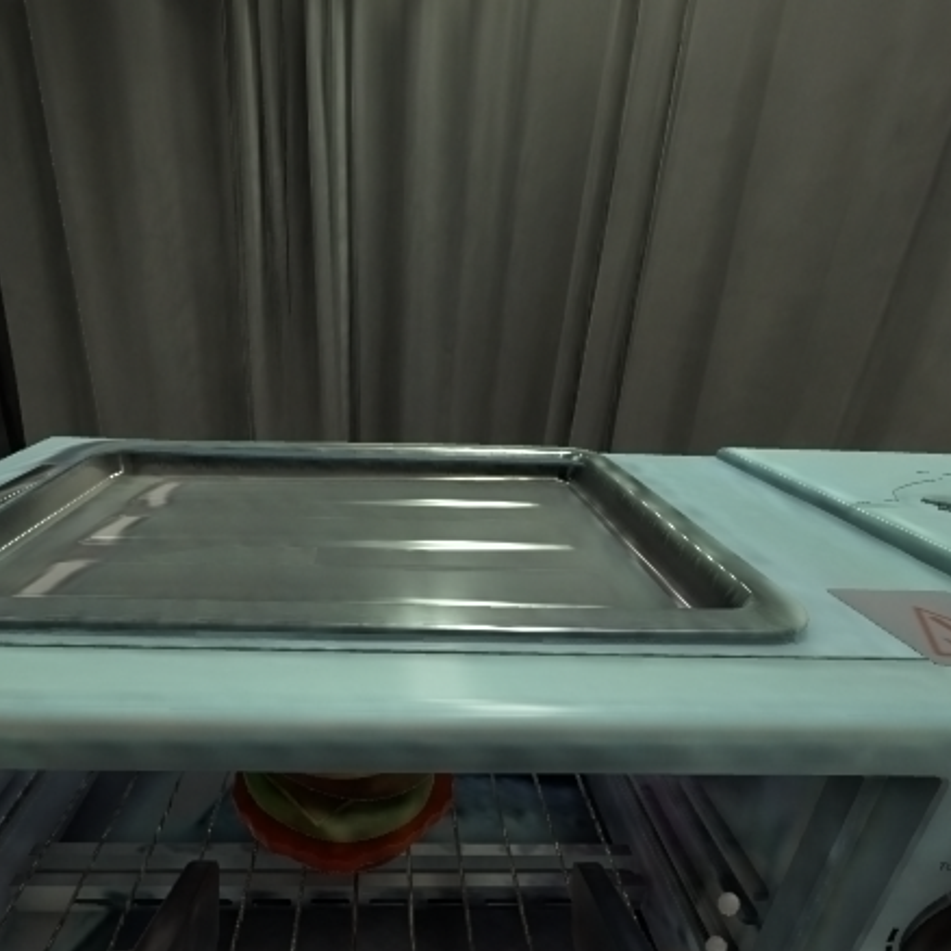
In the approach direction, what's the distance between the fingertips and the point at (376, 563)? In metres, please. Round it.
I'd say 0.02 metres.
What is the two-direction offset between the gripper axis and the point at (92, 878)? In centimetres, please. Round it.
Shift 11 centimetres to the left and 4 centimetres down.
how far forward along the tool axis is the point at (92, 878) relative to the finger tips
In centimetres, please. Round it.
That'd be 6 centimetres.
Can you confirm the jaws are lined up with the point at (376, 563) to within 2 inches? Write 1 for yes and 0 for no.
0
